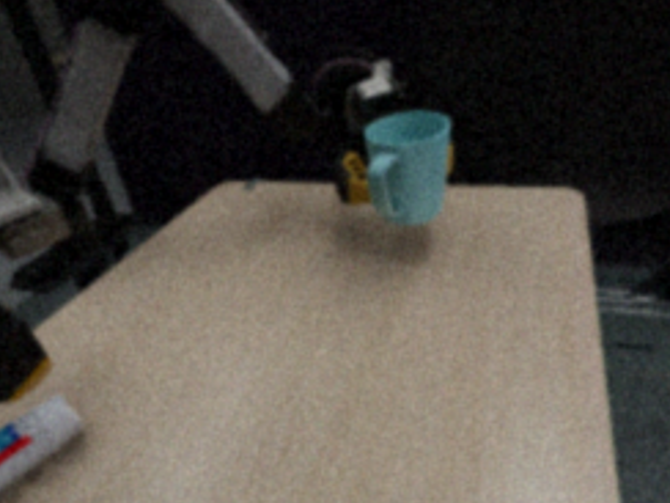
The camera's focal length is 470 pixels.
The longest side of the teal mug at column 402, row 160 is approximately 0.130 m.
